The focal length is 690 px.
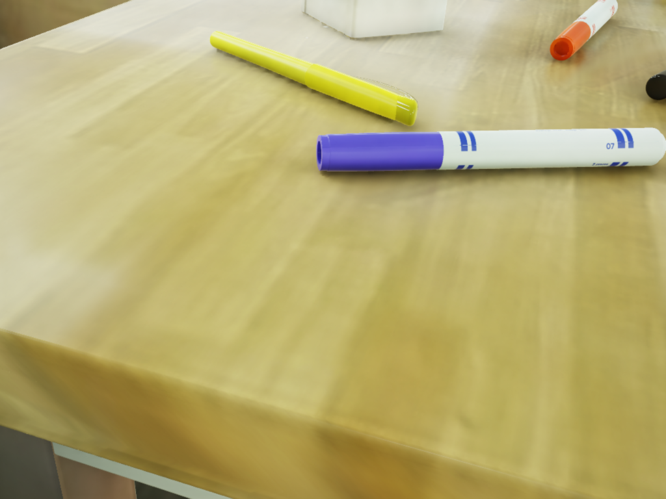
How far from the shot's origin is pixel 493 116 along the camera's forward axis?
31.4 centimetres

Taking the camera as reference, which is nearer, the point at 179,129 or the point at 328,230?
the point at 328,230

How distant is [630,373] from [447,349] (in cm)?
4.5

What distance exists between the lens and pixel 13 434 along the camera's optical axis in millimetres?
239

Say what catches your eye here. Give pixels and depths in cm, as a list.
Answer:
- yellow highlighter pen (239,50): 35.2 cm
- white marker (540,151): 26.0 cm

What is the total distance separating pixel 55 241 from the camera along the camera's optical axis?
20.3 centimetres

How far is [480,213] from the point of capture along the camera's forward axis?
23.5cm

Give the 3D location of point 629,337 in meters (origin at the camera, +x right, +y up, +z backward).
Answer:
(0.078, -0.023, -0.183)

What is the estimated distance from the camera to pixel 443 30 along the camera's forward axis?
43.7cm

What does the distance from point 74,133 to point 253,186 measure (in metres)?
0.081

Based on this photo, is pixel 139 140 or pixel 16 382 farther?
pixel 139 140

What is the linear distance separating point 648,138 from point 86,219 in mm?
209

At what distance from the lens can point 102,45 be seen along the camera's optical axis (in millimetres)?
363

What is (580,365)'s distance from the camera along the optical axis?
0.172 meters

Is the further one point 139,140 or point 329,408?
point 139,140

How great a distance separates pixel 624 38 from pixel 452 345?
1.175ft

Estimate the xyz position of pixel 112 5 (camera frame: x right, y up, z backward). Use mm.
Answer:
(-604, 670, -1895)

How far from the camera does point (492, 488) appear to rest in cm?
14.4
